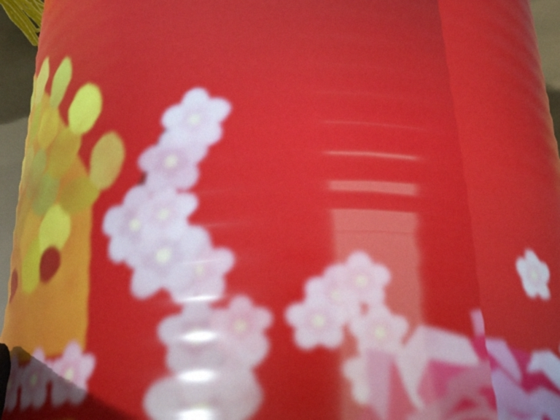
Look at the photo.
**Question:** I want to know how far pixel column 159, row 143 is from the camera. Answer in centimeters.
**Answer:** 8.5 centimeters

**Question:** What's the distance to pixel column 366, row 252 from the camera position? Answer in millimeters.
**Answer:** 76 millimeters

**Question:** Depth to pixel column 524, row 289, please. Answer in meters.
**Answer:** 0.083 meters

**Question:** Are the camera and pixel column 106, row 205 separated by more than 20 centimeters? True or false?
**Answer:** false

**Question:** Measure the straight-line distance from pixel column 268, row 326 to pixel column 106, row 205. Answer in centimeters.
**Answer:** 2.9 centimeters

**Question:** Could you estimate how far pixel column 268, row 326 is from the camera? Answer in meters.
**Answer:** 0.073 meters

